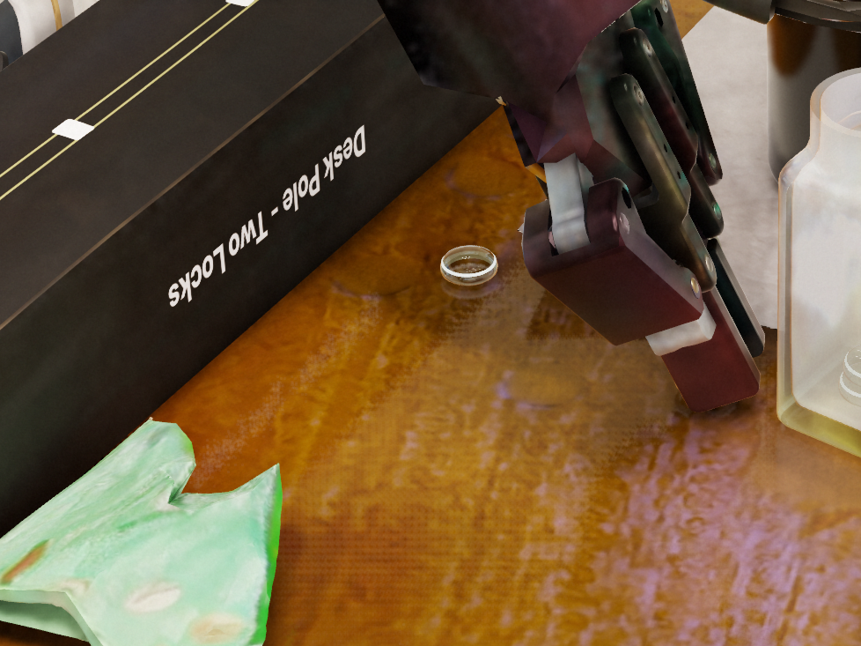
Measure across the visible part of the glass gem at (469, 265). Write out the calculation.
True span ~ 1.7 cm
Edge pixels: (440, 265), (498, 265)
Span in the image = 498 - 440 = 58 px
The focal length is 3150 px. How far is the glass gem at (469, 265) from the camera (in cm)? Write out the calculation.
Depth = focal length * true span / span in the image = 3150 * 1.7 / 58 = 92.3 cm
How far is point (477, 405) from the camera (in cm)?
90.2
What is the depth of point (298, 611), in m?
0.831
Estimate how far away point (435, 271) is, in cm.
95.9
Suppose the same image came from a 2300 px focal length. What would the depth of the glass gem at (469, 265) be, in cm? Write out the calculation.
Depth = focal length * true span / span in the image = 2300 * 1.7 / 58 = 67.4 cm
